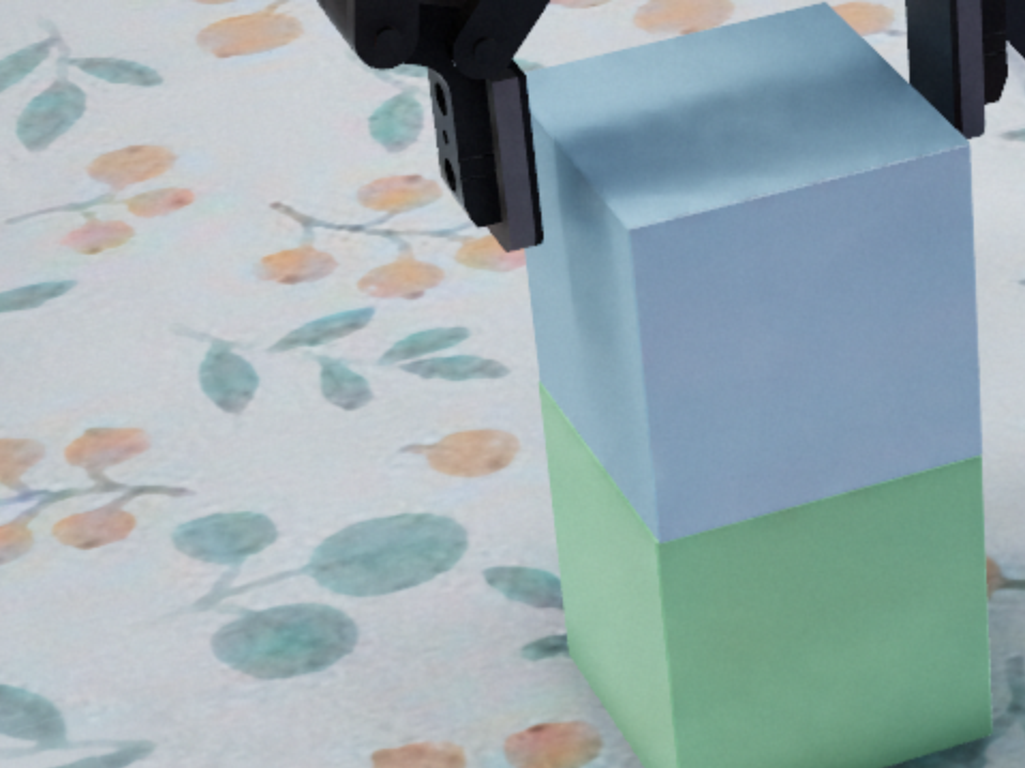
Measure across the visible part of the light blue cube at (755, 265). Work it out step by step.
Physical size ≈ 9.8 cm
Endpoints: (700, 29), (811, 500)
Apparent size = sqrt((811 - 700)^2 + (500 - 29)^2) = 484 px
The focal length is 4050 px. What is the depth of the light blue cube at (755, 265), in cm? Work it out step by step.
Distance = focal length * physical size / apparent size = 4050 * 9.8 / 484 = 82.0 cm
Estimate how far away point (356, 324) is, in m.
1.00
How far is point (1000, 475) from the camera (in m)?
0.93
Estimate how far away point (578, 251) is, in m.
0.78
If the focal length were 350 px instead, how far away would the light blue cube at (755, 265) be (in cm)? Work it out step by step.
Distance = focal length * physical size / apparent size = 350 * 9.8 / 484 = 7.1 cm
